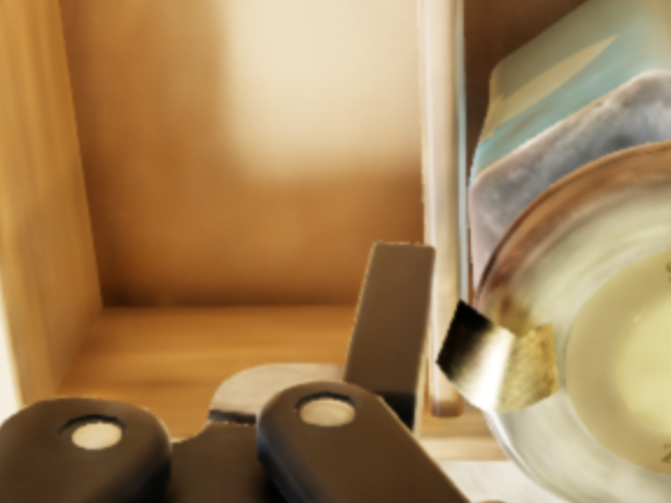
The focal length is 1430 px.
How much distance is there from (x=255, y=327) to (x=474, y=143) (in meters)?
0.048

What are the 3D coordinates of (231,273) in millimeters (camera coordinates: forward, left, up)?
(248, 18, -4)

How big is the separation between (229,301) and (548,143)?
0.093 meters

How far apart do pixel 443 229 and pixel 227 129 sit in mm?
53

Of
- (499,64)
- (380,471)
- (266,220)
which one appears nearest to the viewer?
(380,471)

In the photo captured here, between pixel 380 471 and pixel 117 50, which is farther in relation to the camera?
pixel 117 50

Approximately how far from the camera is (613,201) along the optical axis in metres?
0.153

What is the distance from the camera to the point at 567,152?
16.9 centimetres

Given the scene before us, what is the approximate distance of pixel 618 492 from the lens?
0.168 meters

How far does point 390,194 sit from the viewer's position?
239mm

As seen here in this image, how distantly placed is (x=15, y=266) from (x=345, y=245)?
0.059 meters

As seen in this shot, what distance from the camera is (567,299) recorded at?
15.9 centimetres

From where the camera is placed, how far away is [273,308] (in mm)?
249

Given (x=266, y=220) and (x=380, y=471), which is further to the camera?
(x=266, y=220)

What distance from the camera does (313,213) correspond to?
242 mm

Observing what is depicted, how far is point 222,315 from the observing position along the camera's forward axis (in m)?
0.248

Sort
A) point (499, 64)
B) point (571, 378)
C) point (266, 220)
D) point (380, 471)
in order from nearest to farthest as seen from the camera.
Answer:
point (380, 471)
point (571, 378)
point (499, 64)
point (266, 220)

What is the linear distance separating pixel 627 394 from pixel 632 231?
21 mm

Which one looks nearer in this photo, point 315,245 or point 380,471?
point 380,471

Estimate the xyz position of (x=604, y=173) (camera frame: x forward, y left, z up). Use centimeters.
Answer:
(15.5, -2.9, 0.9)

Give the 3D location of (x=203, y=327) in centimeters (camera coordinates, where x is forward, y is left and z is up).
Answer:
(24.4, 2.2, -1.3)

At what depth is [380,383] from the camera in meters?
0.132
